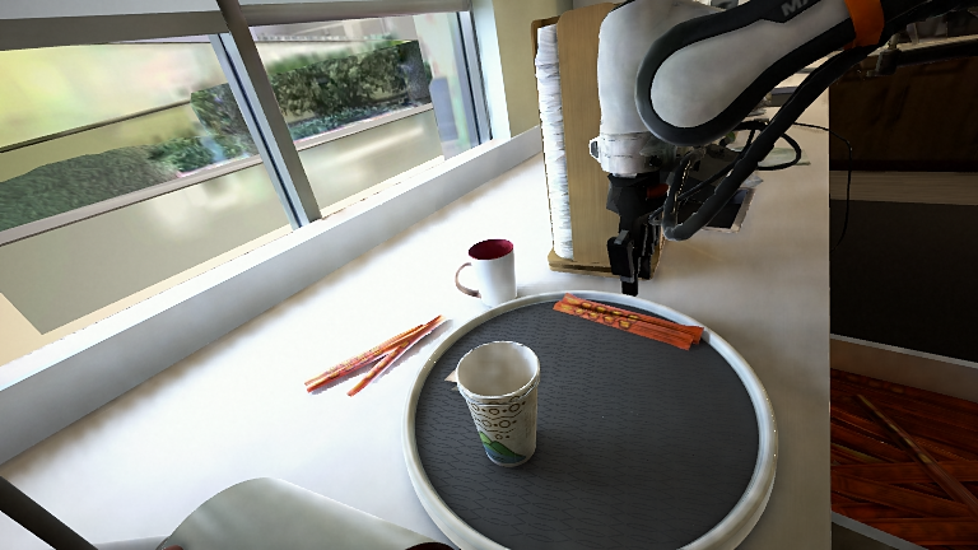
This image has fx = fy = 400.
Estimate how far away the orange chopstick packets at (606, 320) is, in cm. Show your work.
Real span ≈ 21.9 cm
Edges: (554, 306), (691, 343)
Apparent span = √((691 - 554)² + (343 - 306)²) = 142 px
Distance from the camera = focal length × real span / apparent span = 400 × 21.9 / 142 = 61.7 cm
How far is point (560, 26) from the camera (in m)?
0.611
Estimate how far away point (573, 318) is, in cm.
66.5
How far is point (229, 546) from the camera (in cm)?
14.9
